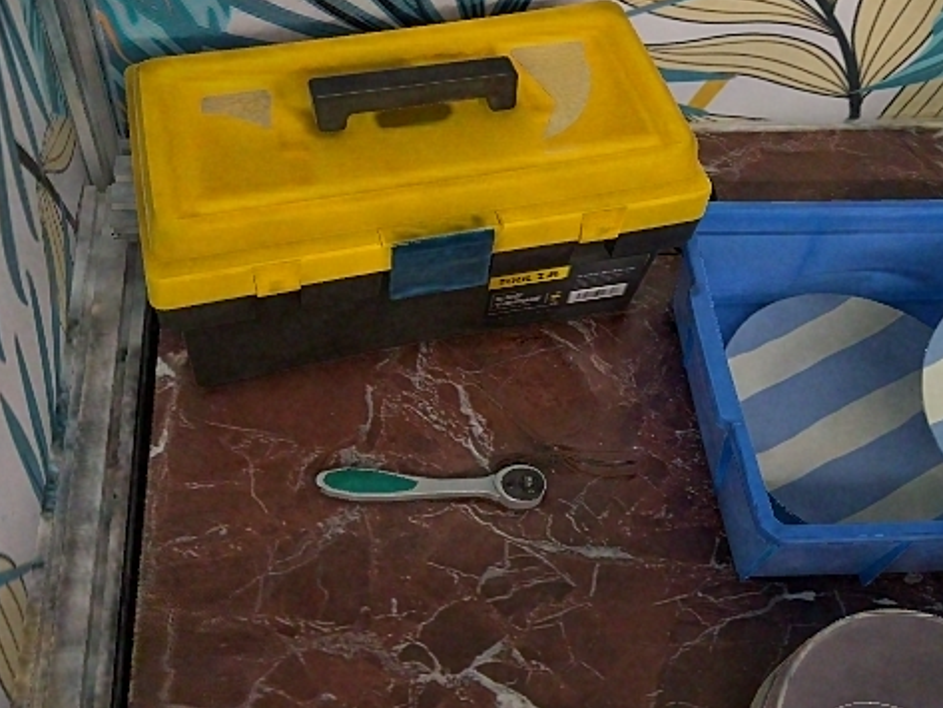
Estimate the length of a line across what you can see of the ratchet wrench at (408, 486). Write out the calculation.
True size ≈ 14.8 cm
Edges: (317, 486), (545, 486)
Size in the image = 545 - 317 = 228 px
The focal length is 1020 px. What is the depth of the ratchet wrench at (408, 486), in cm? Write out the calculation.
Depth = focal length * true size / size in the image = 1020 * 14.8 / 228 = 66.2 cm
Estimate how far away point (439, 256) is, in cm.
61.6
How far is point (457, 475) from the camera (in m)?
0.678
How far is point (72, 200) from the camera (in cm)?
81.4
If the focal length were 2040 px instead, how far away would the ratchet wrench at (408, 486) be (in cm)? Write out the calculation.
Depth = focal length * true size / size in the image = 2040 * 14.8 / 228 = 132.4 cm
